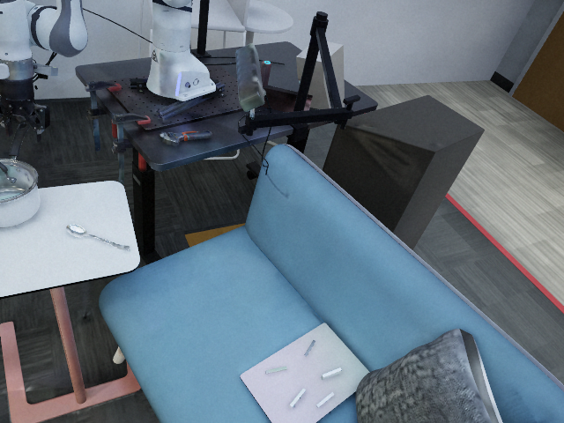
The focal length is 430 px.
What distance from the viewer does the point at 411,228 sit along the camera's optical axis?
1.990m

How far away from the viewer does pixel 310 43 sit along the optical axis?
1.317 m

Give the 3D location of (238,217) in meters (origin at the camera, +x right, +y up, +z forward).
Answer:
(-0.222, -0.029, 2.206)

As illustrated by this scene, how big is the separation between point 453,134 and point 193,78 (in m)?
1.005

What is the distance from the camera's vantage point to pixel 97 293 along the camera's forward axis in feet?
5.664

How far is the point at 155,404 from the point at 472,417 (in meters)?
0.731

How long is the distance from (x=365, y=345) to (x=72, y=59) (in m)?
2.329

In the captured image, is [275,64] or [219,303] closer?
[219,303]

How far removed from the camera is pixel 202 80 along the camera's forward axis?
4.631ft

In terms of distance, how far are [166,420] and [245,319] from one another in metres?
0.325

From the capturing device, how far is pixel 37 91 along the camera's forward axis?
8.385ft

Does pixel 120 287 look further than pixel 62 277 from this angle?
Yes

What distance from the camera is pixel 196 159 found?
1274 millimetres

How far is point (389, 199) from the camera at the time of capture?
1733mm

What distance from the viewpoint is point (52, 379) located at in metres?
1.455

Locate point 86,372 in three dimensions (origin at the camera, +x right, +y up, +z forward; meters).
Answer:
(-0.672, -0.553, 1.495)

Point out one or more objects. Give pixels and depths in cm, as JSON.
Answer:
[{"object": "black handled steel pot", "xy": [8, 217], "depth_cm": 107.5}, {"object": "adjustable wrench", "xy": [174, 141], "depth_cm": 126.0}, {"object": "silver spoon", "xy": [71, 228], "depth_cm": 113.4}, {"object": "thin rectangular board", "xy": [306, 396], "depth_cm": 110.3}]

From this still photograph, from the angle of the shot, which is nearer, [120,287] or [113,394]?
[120,287]
